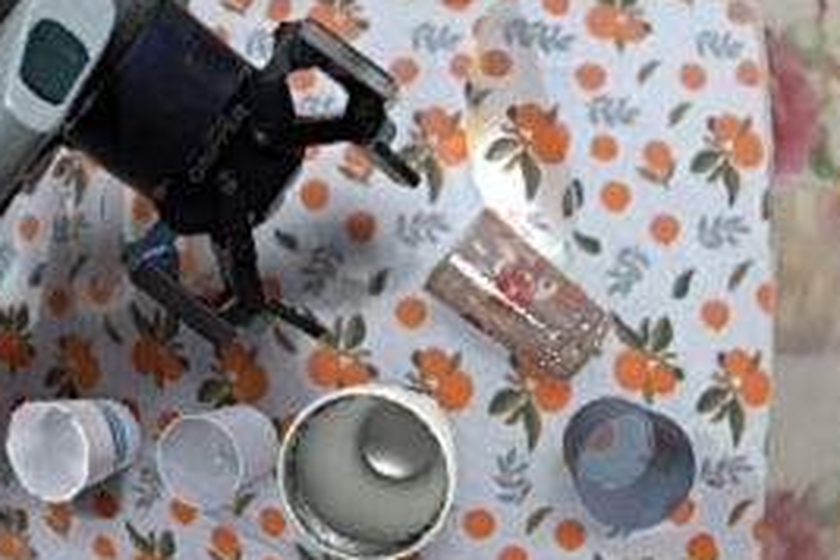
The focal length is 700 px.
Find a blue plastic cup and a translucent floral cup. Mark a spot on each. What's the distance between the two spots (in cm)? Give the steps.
Blue plastic cup: at (637, 473), depth ≈ 45.0 cm
Translucent floral cup: at (482, 294), depth ≈ 40.6 cm
Offset in the image plane ≈ 16.1 cm
Depth offset = 45.0 - 40.6 = 4.4 cm
Straight-line distance = sqrt(offset in the image plane^2 + depth offset^2) = sqrt(16.1^2 + 4.4^2) = 16.7 cm
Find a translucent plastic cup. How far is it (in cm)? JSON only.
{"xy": [250, 451], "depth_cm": 39.8}
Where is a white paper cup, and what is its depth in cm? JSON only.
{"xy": [70, 460], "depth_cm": 43.5}
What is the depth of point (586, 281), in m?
0.465
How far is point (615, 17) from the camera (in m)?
0.481
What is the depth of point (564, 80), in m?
0.477
